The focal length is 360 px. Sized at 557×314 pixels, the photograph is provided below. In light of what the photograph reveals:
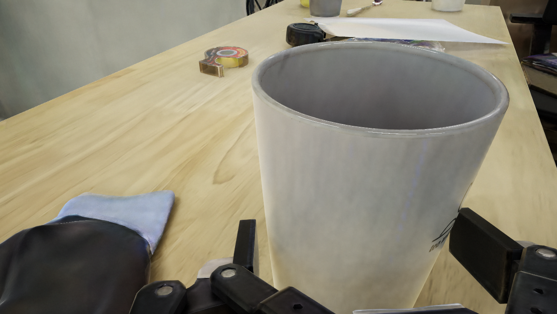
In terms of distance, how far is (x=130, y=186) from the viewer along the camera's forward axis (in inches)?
10.96

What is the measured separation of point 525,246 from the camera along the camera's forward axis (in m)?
0.126

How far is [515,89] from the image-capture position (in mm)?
433

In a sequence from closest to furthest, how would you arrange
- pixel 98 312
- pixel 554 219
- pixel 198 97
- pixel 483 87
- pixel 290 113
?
pixel 290 113
pixel 483 87
pixel 98 312
pixel 554 219
pixel 198 97

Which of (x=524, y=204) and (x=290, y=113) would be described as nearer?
(x=290, y=113)

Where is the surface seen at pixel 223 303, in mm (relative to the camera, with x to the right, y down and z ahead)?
(-16, 43, 105)

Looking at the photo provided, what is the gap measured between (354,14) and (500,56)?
0.348m

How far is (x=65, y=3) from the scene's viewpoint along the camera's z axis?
1.162 metres

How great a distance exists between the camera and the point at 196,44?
0.603m

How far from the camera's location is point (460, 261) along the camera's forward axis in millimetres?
149

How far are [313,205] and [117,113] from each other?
0.336 m

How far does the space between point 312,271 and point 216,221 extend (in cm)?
12.7

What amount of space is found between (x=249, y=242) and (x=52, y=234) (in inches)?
5.18

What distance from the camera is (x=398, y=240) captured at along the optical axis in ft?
0.371

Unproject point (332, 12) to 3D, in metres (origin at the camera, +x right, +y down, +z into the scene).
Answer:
(0.109, -0.292, 0.720)

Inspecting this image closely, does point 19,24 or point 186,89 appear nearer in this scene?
point 186,89

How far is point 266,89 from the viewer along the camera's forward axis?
0.443ft
